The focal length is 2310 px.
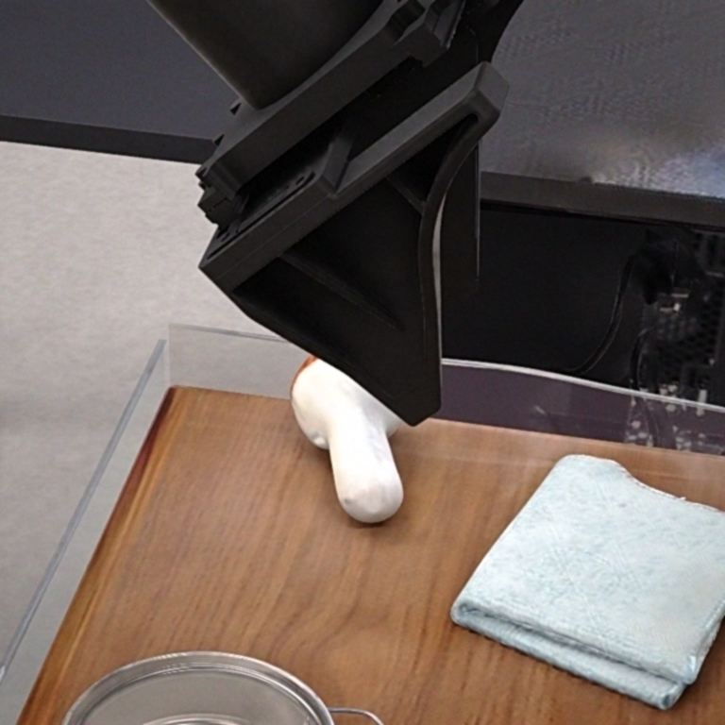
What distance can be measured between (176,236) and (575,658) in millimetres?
1612

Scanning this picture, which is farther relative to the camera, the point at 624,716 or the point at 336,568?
the point at 336,568

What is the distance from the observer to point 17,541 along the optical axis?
203.3cm

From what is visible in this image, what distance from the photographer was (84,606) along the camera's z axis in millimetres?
924

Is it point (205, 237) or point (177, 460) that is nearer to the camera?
point (177, 460)

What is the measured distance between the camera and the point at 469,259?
0.730 metres

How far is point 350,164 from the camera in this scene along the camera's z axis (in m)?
0.635

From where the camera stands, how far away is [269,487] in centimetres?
99.1

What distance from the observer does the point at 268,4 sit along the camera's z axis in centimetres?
62.9

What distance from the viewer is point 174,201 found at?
8.279 feet

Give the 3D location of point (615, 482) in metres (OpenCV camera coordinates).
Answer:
(0.107, 0.051, 0.977)

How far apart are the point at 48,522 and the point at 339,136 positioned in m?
1.456

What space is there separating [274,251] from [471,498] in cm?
36.9

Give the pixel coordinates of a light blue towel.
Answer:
[642,557]

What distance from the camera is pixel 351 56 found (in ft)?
2.037

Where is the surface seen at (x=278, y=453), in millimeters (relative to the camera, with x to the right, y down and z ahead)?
(-37, 40, 1011)

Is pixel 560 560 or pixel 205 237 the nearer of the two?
pixel 560 560

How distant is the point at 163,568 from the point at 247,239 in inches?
13.16
